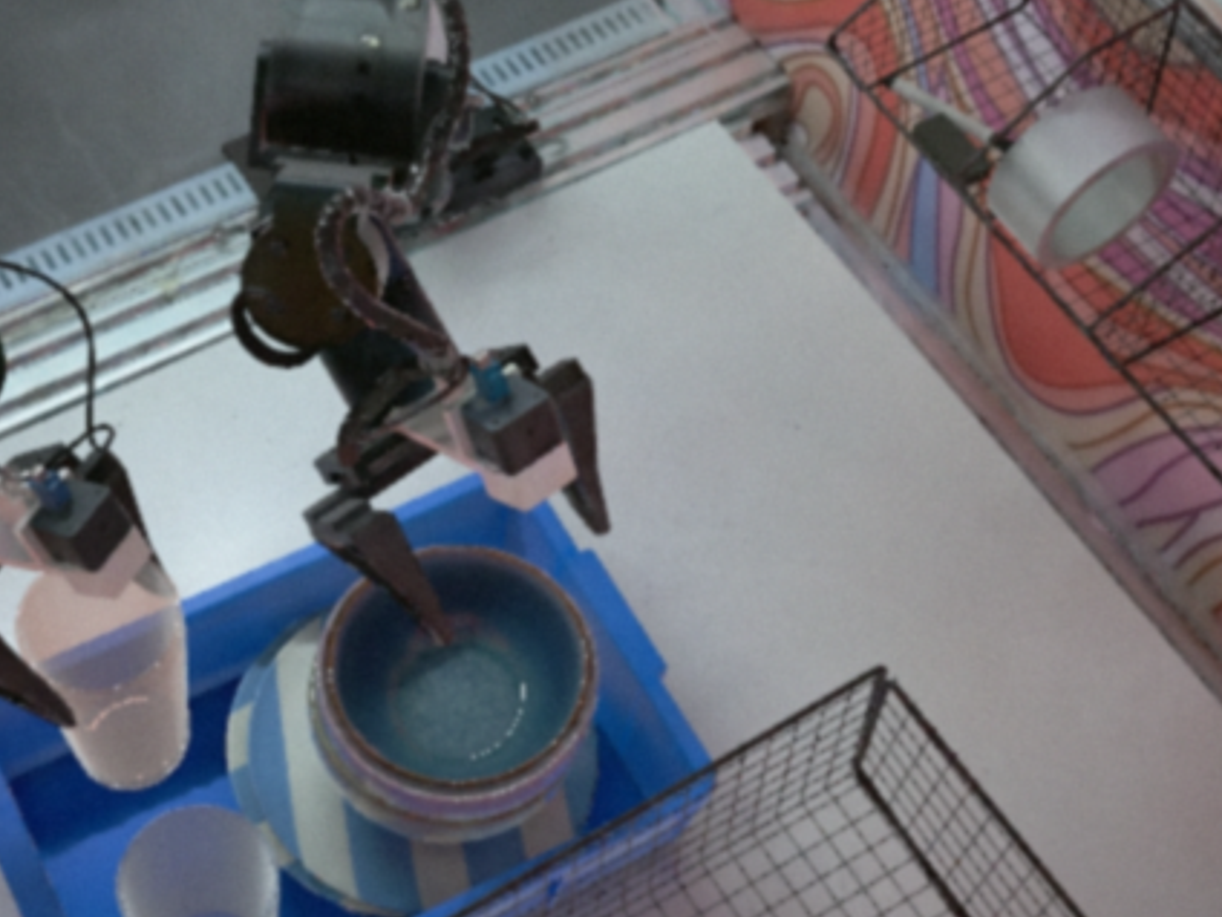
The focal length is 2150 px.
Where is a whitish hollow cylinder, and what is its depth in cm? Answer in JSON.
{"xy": [1064, 223], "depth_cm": 120.6}
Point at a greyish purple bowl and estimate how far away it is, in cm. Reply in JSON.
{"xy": [416, 797], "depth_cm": 111.7}
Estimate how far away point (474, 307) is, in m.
1.473
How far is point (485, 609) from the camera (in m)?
1.215
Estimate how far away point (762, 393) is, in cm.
145.0
